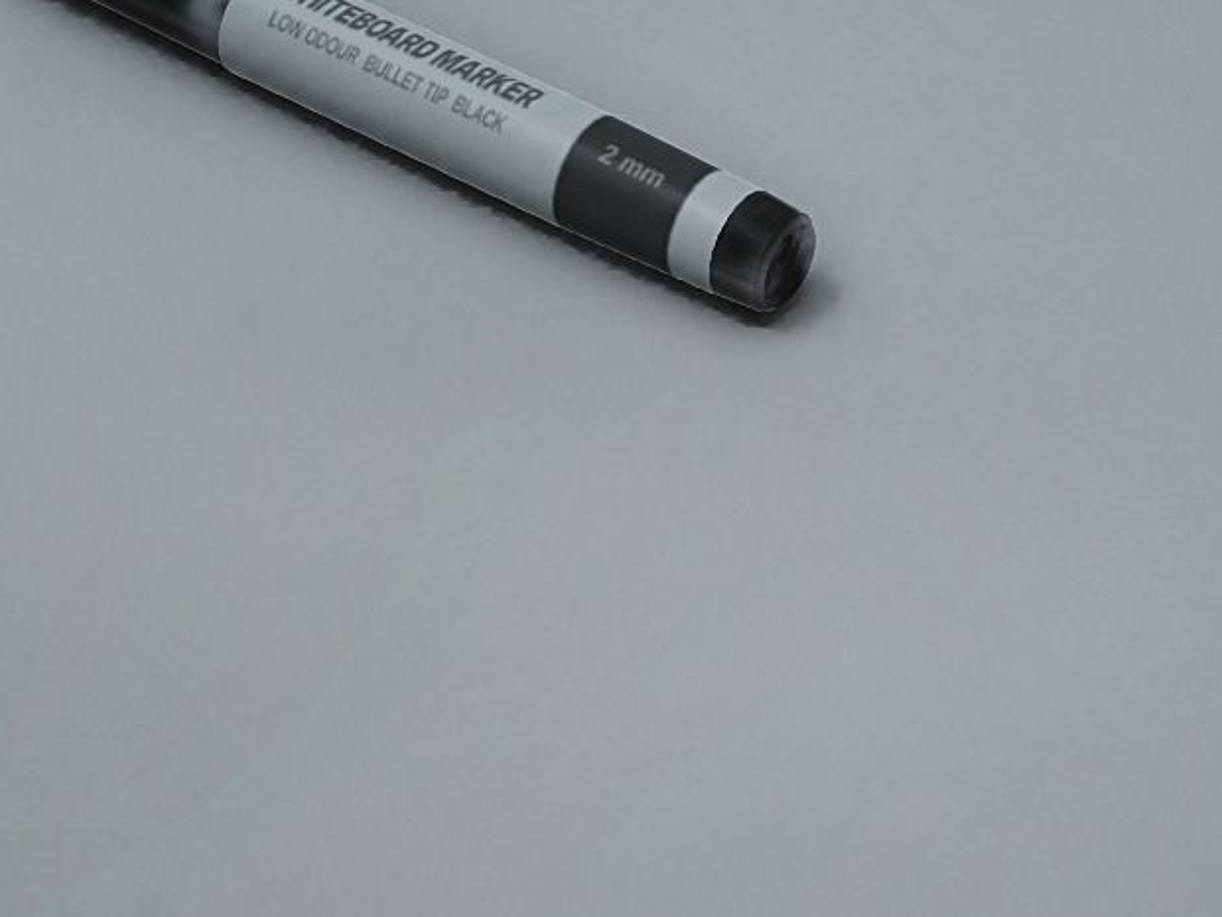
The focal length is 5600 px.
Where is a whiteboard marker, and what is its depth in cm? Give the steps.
Position in the image: (328, 38)
Opposite edges: (491, 195), (544, 83)
Span in pixels = sqrt((544 - 491)^2 + (195 - 83)^2) = 124 px
Actual span: about 1.8 cm
Depth = focal length * actual span / span in pixels = 5600 * 1.8 / 124 = 81.3 cm
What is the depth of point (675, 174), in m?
0.816
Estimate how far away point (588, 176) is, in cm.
82.0
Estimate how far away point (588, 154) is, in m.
0.821
